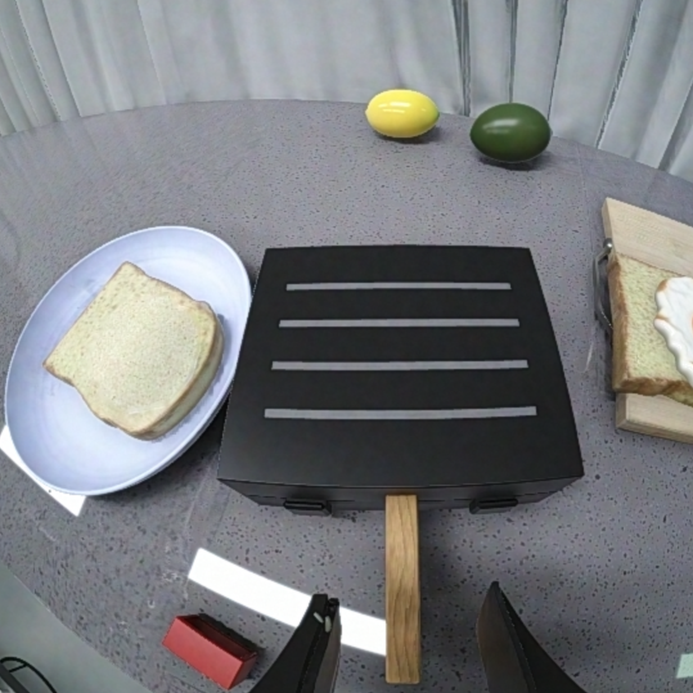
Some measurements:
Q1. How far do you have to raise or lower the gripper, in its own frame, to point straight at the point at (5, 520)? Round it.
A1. Down 7 cm.

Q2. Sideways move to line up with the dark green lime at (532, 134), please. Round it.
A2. Right 13 cm.

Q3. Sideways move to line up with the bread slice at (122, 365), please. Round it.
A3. Left 18 cm.

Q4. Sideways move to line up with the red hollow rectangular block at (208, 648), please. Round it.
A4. Left 9 cm.

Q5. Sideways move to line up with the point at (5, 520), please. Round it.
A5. Left 29 cm.

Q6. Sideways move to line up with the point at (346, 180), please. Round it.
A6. Left 5 cm.

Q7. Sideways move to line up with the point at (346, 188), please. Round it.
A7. Left 5 cm.

